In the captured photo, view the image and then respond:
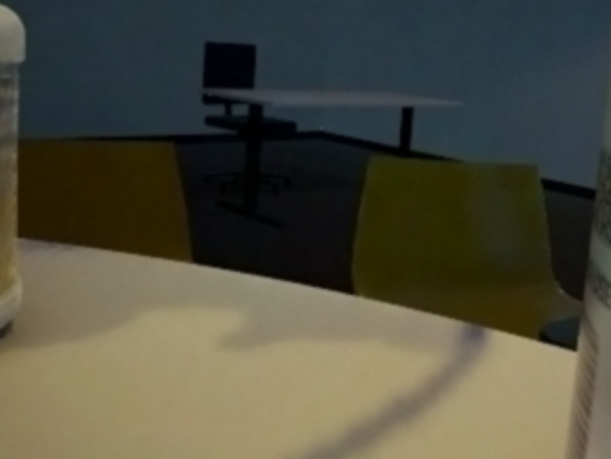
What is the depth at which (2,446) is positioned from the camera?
0.153 metres

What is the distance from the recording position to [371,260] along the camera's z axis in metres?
1.240

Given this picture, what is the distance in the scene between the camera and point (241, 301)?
22.9cm

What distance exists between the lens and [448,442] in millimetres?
156

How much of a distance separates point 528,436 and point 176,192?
4.208 ft

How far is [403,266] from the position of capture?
1281 millimetres

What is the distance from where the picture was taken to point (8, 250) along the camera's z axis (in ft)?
0.650

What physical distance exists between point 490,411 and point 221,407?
0.178ft

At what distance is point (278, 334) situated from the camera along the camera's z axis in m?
0.206

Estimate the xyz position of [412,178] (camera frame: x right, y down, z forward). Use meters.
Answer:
(0.171, -0.080, 1.288)

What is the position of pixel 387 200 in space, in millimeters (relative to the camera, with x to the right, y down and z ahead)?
(127, -45, 1255)

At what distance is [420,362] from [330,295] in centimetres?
5.0

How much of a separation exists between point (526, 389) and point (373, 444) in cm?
4.3

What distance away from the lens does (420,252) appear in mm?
1302

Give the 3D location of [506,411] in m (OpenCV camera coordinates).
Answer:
(0.042, 0.038, 0.169)

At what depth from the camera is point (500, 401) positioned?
17.3 cm
